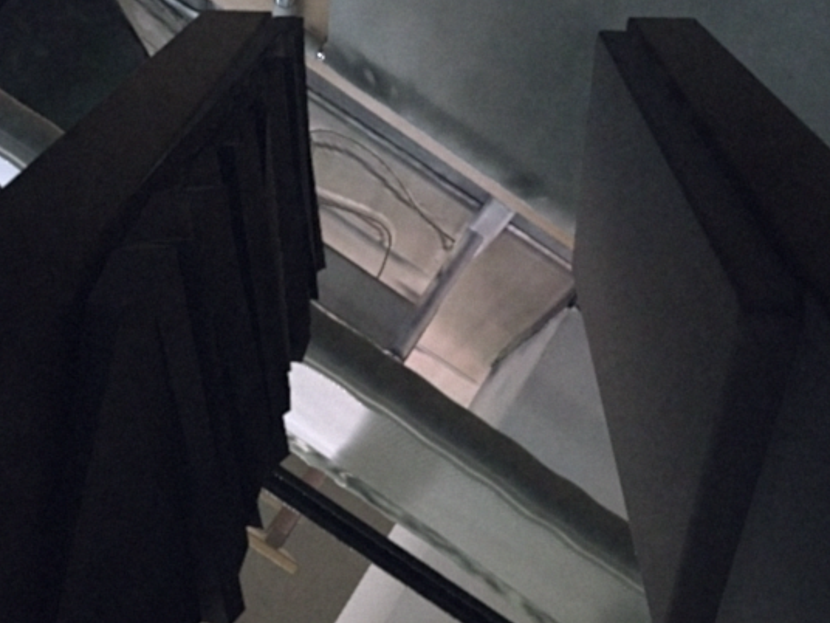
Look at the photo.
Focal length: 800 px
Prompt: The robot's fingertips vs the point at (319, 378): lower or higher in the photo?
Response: higher

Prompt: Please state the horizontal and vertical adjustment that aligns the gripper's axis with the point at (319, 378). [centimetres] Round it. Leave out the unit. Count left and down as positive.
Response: (+3, +9)

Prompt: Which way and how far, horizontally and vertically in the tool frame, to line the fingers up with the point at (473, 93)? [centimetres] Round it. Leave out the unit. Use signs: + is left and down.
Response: (-1, +11)

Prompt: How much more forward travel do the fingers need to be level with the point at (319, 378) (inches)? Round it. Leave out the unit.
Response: 3

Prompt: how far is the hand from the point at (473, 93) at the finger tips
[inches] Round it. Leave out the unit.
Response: 13

